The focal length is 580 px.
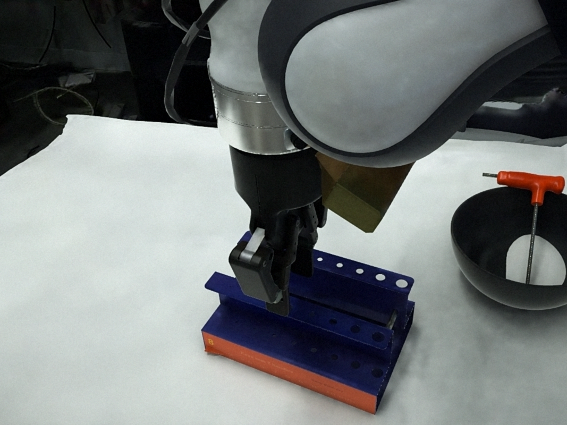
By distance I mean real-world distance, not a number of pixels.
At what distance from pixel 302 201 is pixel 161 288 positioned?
1.050ft

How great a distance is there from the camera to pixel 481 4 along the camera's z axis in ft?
0.704

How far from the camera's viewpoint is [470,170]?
79.7 centimetres

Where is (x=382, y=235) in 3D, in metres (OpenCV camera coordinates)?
(0.126, 0.029, 0.740)

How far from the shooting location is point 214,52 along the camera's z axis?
37.3 cm

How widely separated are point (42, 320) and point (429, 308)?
43.4cm

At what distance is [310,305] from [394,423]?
0.133 m

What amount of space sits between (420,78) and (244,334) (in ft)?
1.346

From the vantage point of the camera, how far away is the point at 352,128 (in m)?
0.250

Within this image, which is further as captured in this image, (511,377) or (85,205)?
(85,205)

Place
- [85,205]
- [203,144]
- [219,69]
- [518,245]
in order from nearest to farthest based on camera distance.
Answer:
1. [219,69]
2. [518,245]
3. [85,205]
4. [203,144]

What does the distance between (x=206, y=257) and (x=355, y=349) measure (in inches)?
9.49

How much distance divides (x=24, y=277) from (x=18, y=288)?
18 mm

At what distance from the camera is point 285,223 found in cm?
45.5

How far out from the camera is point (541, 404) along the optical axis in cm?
54.5

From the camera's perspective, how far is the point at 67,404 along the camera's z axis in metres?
0.578

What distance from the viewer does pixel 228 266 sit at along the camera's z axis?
711 millimetres

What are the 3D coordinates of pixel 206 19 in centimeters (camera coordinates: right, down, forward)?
(-4.1, -10.3, 31.3)

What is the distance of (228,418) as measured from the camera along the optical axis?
0.552 m

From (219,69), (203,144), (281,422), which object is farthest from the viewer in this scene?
(203,144)

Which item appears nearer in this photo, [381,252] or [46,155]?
[381,252]

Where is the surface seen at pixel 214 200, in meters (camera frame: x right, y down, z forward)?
(-0.094, -0.017, 0.799)

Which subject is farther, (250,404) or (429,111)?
(250,404)
